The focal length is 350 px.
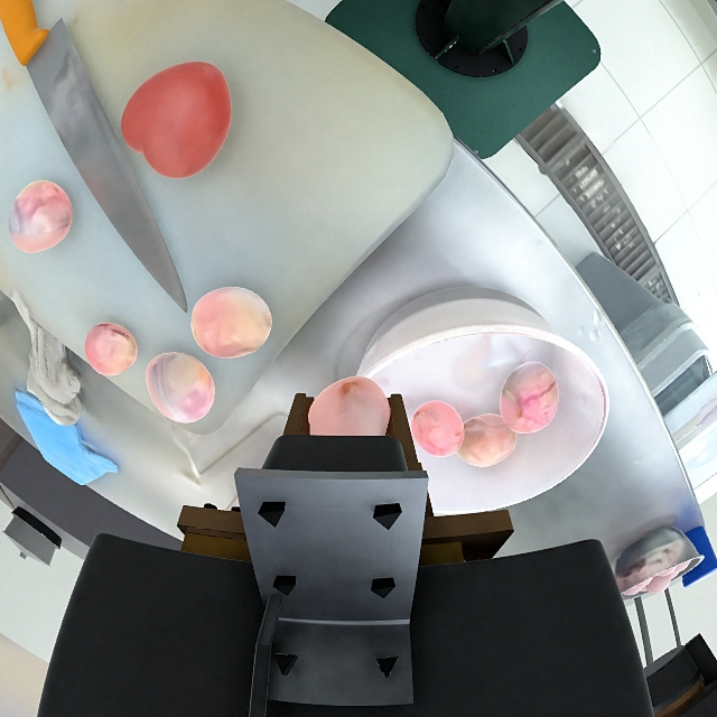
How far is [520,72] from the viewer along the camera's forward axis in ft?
1.743

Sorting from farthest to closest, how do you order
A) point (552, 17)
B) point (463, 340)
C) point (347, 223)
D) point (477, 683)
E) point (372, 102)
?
point (552, 17) > point (463, 340) > point (347, 223) > point (372, 102) > point (477, 683)

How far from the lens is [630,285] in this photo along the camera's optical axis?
30.18 inches

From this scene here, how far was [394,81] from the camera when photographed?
5.28 inches

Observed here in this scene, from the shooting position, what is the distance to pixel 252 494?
46mm

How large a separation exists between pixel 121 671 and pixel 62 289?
0.306m

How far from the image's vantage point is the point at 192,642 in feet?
0.159

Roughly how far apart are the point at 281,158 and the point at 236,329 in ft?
0.321

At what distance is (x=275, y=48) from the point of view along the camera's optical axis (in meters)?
0.125

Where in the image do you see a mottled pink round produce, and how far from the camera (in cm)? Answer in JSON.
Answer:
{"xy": [540, 399], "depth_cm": 23.0}

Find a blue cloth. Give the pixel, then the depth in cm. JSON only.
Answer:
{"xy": [54, 449], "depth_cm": 44.7}

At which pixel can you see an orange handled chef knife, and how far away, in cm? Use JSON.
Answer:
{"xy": [126, 214], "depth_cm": 18.0}

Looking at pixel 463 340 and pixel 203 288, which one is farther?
pixel 463 340

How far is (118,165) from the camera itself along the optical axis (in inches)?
6.24

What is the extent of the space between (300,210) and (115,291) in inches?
6.42

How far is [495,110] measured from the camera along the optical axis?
59.9cm

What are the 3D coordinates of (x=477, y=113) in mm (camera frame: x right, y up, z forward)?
(264, 541, 611)

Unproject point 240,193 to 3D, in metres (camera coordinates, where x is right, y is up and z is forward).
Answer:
(-0.067, 0.094, 0.176)

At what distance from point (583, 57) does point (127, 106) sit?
0.923m

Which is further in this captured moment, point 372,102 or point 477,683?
point 372,102

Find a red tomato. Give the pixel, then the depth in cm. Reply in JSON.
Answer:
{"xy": [185, 131], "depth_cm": 11.6}
